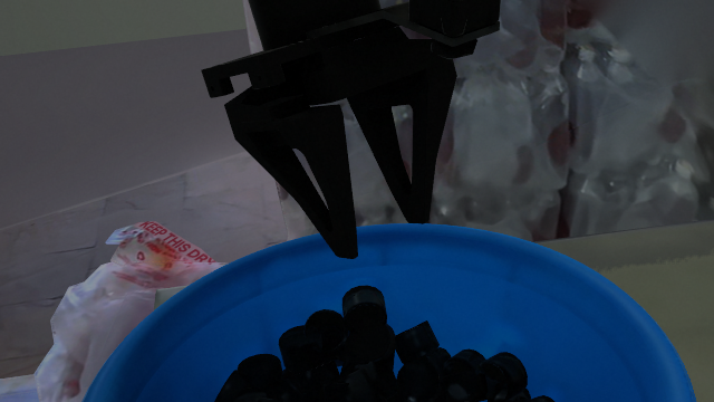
| the spot at (x=401, y=279) camera distance (inches) | 24 |
| range offset the spot at (x=475, y=324) behind the spot at (x=472, y=32) (inches) | 12 |
| nearer item, the spot at (x=424, y=27) vs the spot at (x=247, y=104) | spot at (x=424, y=27) |
| the spot at (x=199, y=357) distance from lens (inches) | 23 |
| the spot at (x=648, y=334) z-depth (inches) | 19 |
